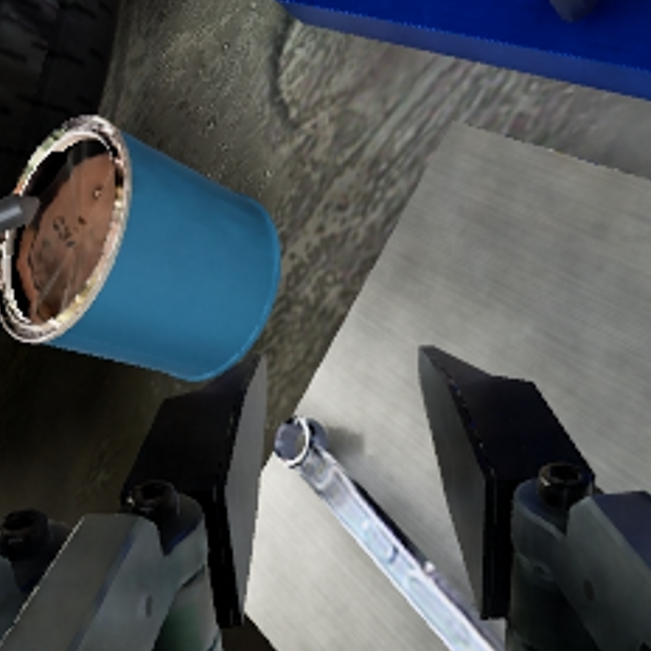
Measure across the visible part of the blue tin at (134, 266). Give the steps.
Actual span ≈ 8.9 cm
Endpoints: (91, 353), (185, 165)
Span in the image = √((185 − 91)² + (353 − 165)²) = 210 px
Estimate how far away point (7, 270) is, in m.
0.325
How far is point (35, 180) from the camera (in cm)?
32.7
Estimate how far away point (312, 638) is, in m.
0.254
